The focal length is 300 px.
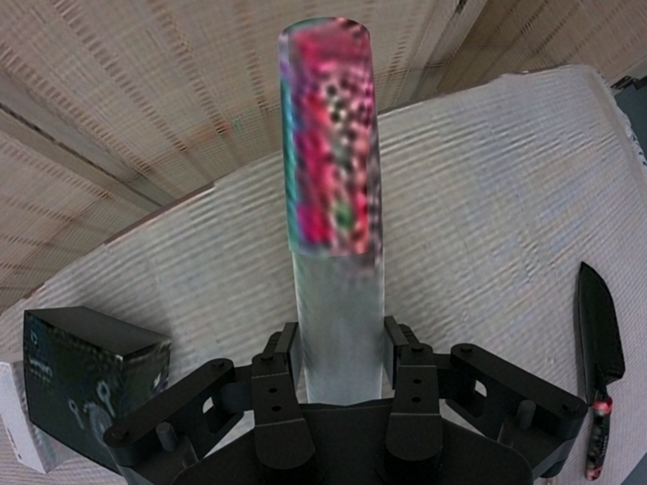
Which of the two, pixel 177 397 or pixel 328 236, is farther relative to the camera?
pixel 328 236

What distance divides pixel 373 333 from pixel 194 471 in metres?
0.09

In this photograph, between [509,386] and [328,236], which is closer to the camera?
[509,386]

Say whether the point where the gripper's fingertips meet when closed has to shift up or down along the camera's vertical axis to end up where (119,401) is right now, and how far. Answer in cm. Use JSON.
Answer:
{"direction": "down", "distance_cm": 5.4}

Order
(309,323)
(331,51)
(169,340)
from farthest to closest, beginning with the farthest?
(169,340) > (309,323) > (331,51)

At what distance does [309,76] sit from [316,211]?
51 millimetres

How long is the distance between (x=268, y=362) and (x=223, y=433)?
0.03m

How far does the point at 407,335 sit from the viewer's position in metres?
0.13

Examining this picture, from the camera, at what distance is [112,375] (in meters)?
0.15

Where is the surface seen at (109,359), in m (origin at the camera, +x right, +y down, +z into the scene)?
(-0.137, 0.075, 0.149)

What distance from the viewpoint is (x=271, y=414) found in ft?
0.22

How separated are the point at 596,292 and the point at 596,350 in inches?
2.83

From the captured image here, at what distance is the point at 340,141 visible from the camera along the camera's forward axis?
103 mm

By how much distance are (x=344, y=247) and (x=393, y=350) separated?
47 mm

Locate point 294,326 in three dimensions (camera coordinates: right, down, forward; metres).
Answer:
(-0.014, 0.041, 0.141)

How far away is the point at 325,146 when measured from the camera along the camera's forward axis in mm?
104

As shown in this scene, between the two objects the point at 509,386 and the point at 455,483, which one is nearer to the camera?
the point at 455,483

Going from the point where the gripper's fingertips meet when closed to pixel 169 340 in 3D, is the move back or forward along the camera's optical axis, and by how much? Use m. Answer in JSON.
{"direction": "forward", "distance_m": 0.074}

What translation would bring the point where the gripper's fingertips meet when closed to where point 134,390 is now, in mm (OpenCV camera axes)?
(-140, 54, 17)

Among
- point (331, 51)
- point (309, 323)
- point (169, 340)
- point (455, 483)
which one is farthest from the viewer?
point (169, 340)

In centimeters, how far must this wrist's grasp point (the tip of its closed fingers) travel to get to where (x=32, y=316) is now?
22.8

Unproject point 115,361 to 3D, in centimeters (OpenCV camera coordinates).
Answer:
(-13.2, 7.6, 14.9)

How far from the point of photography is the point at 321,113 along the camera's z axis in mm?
101

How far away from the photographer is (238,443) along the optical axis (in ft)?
0.20

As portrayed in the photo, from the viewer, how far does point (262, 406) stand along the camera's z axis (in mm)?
70

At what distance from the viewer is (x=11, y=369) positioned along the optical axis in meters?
0.15

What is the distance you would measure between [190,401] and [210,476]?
3.3cm
